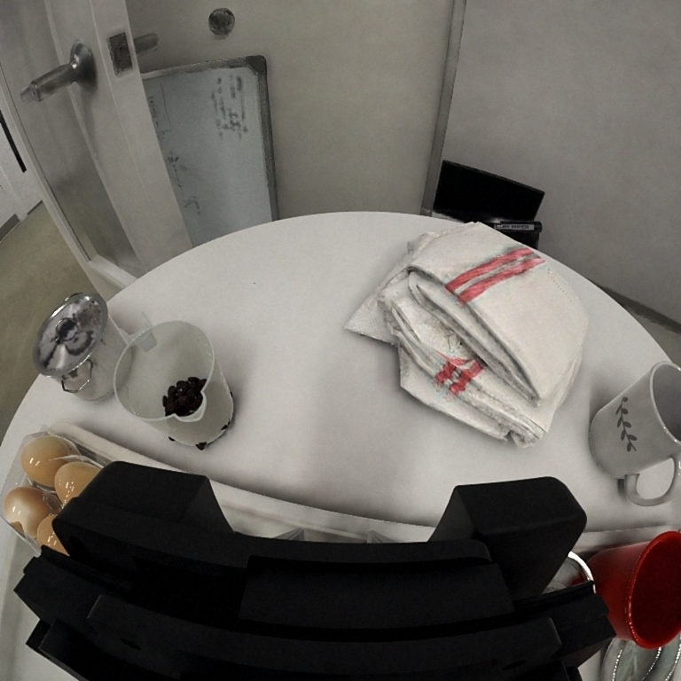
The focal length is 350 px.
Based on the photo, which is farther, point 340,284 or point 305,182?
point 305,182

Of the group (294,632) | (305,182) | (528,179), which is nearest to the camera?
(294,632)

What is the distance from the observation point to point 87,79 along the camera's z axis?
0.948 feet

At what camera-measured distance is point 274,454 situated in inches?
10.81

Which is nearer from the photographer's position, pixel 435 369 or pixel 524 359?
pixel 524 359

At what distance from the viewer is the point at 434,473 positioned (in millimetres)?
265

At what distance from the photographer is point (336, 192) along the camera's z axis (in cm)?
72.3

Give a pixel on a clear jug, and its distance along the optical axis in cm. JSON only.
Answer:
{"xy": [183, 358], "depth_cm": 28.2}

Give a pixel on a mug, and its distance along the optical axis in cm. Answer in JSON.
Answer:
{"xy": [633, 435], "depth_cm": 21.0}

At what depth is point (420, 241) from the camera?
0.36m

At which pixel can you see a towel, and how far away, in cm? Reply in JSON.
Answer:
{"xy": [507, 336], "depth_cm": 24.0}

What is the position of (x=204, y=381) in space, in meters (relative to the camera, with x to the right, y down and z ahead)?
(-0.119, 0.036, 0.287)

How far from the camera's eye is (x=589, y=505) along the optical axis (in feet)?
0.78

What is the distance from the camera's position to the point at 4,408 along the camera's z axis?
39.36 inches

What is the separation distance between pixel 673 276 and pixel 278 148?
0.92 metres

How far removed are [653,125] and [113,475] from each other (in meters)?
0.72

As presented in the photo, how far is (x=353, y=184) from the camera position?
2.268 feet

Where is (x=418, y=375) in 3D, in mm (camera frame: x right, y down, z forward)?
(64, 29, 282)

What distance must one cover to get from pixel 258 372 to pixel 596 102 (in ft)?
2.10

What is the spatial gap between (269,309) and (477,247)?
8.71 inches
